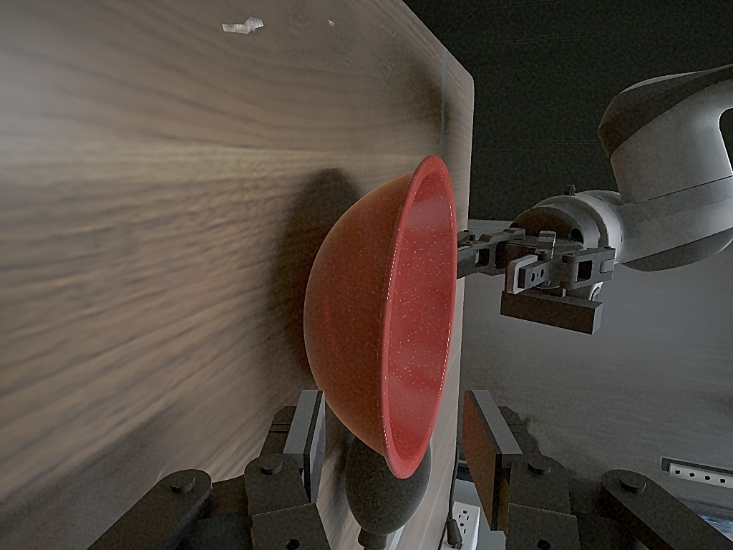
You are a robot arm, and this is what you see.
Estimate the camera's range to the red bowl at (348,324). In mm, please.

205

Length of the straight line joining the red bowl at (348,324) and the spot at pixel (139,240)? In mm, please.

89

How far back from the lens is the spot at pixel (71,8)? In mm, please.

119

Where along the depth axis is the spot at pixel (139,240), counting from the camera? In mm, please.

145

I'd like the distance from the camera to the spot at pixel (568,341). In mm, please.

1819

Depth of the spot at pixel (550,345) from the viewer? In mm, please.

1842

